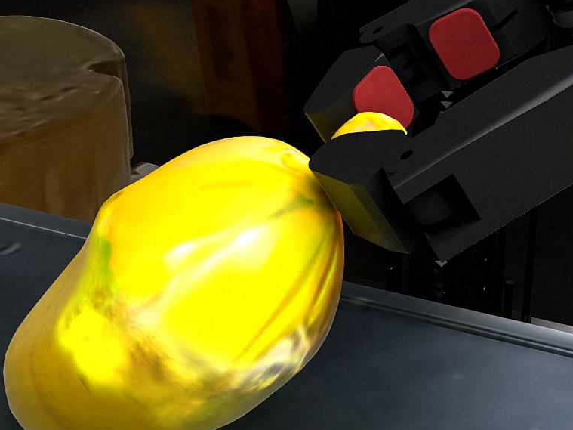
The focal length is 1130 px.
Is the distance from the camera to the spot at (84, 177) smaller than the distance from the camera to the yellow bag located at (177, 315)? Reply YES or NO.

NO

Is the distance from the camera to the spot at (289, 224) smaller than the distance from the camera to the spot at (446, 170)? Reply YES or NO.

NO

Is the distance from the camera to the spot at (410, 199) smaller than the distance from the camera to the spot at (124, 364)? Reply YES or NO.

YES

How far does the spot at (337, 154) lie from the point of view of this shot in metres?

0.484 m

